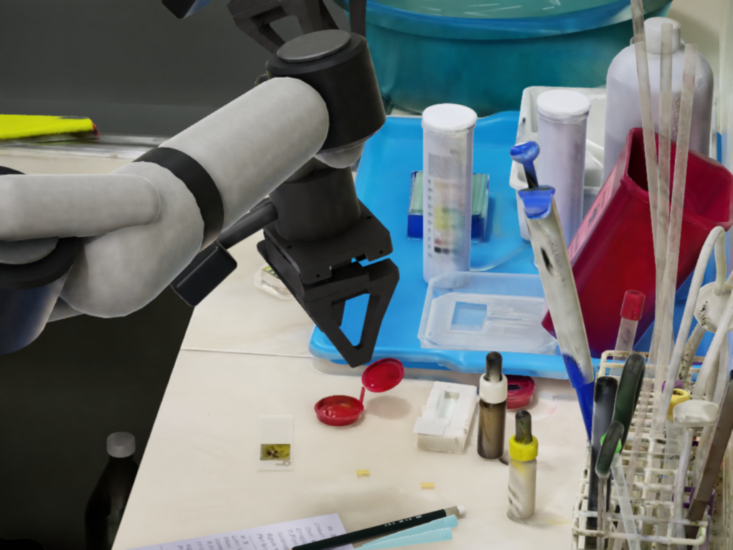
Query: Depth to the yellow collared dropper bottle @ (517,483), please. No need to be exact. Use a full sentence.
Result: The yellow collared dropper bottle @ (517,483) lies at roughly 1.8 m from the camera.
Query: I want to know how far the white test strip canister @ (446,198) is from the camera. No need to be exact. Use a full sentence.
Result: The depth of the white test strip canister @ (446,198) is 2.1 m.
Query: what is distance between the white test strip canister @ (446,198) and the long pipette @ (664,66)
No need to be exact. Use a full sentence.
Result: The direct distance between the white test strip canister @ (446,198) and the long pipette @ (664,66) works out to 0.3 m.
